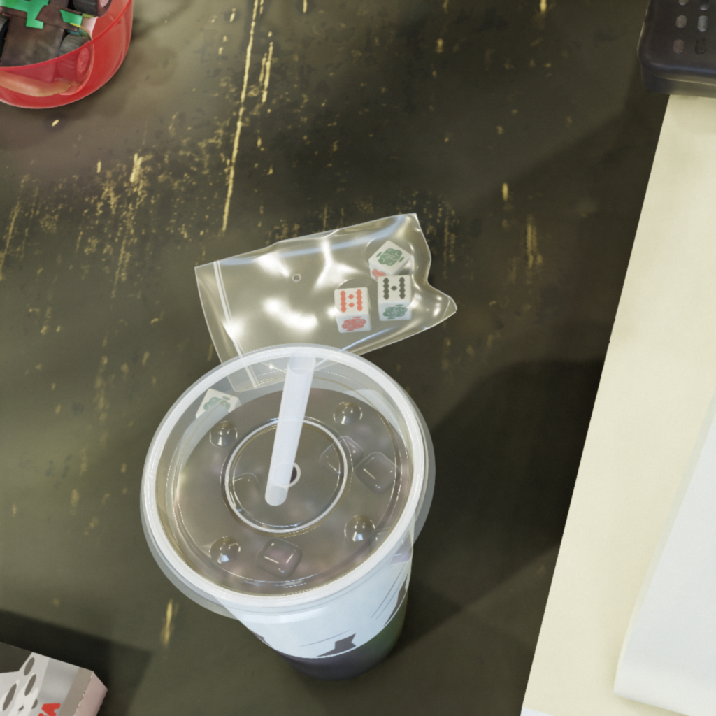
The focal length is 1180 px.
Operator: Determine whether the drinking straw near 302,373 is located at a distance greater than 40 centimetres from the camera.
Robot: No
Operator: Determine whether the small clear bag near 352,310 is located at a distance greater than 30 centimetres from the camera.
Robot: Yes
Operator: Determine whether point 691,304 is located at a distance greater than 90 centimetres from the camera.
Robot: No
